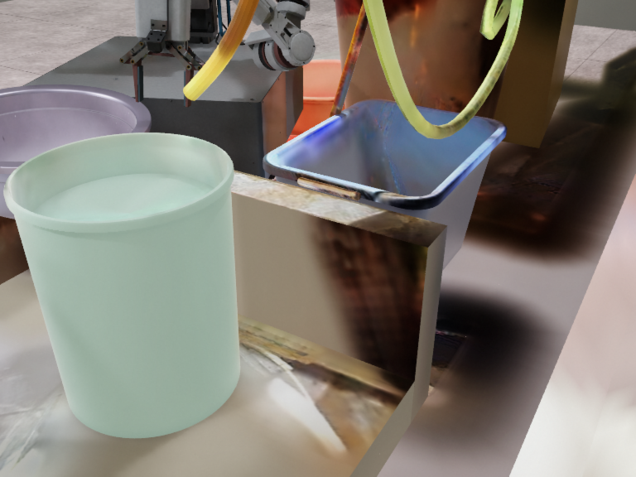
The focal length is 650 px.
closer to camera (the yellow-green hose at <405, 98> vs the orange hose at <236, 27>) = the orange hose
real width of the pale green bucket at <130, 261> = 26.7 centimetres
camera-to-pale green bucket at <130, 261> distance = 78.6 centimetres
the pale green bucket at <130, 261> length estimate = 45.8 centimetres
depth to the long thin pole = 141.7 centimetres
